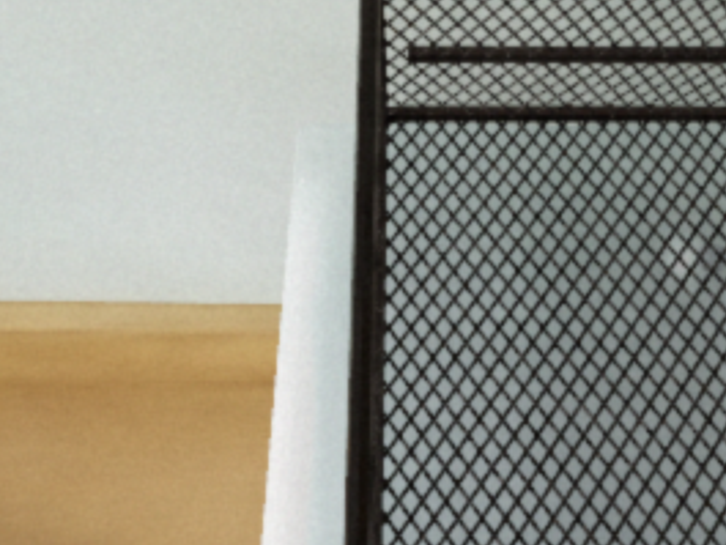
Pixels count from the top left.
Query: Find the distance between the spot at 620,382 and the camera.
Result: The depth is 18.3 cm.
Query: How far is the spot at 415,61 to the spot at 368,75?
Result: Roughly 3.5 cm in a straight line.
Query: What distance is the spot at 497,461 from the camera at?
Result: 17.8 cm.
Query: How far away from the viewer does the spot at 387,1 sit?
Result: 17.3 cm, roughly.
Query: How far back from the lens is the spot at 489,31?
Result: It's roughly 17.9 cm from the lens.
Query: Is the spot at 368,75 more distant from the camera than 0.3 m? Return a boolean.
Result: False
